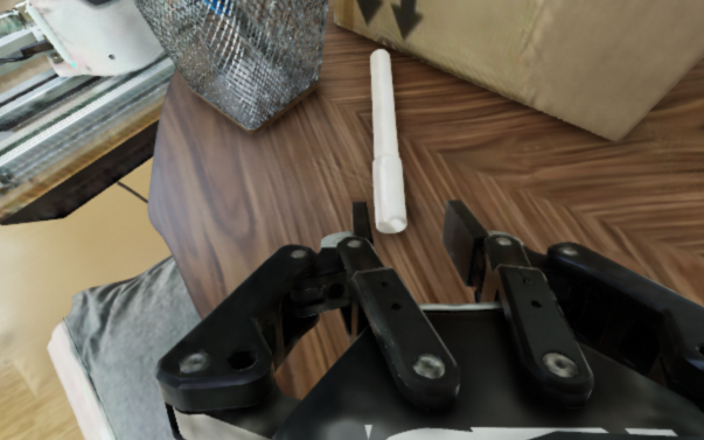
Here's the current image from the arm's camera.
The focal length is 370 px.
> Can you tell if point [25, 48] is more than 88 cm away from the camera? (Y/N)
N
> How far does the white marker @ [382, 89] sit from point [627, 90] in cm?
About 14.5 cm apart.
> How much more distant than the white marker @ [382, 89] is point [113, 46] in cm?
Depth difference is 21.5 cm.
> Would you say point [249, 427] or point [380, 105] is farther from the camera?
That would be point [380, 105].
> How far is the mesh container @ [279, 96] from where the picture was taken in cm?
It's about 23.7 cm away.
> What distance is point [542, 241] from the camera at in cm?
The camera is 21.1 cm from point [542, 241].
